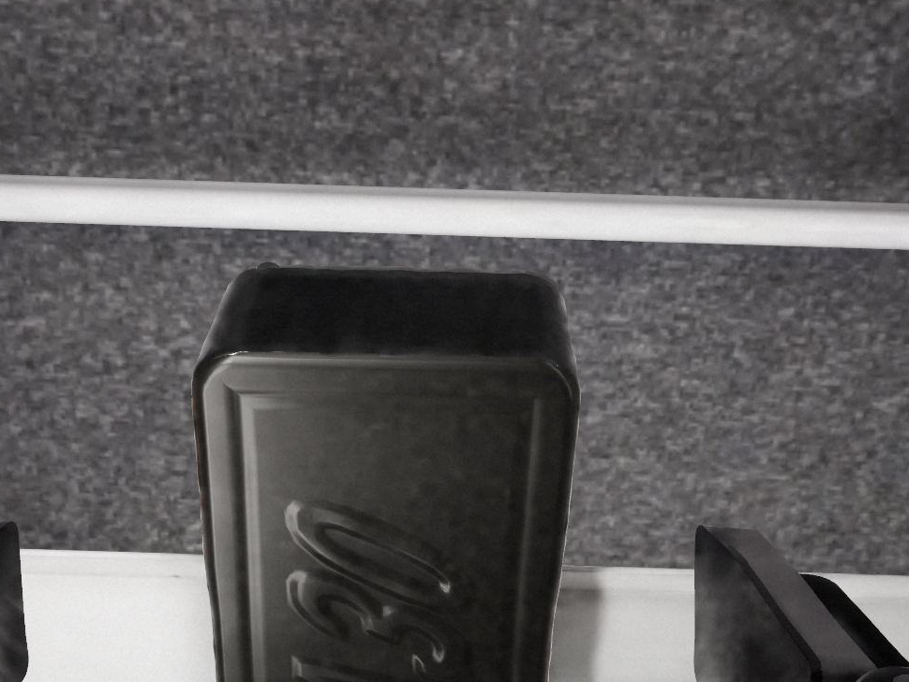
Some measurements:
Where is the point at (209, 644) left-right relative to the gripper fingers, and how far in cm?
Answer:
left: 3.4 cm
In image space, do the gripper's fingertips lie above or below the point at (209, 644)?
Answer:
above
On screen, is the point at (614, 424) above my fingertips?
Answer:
yes
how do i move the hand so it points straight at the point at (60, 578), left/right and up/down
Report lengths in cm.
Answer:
left: 6.0 cm, down: 2.4 cm
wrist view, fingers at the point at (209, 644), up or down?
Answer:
down
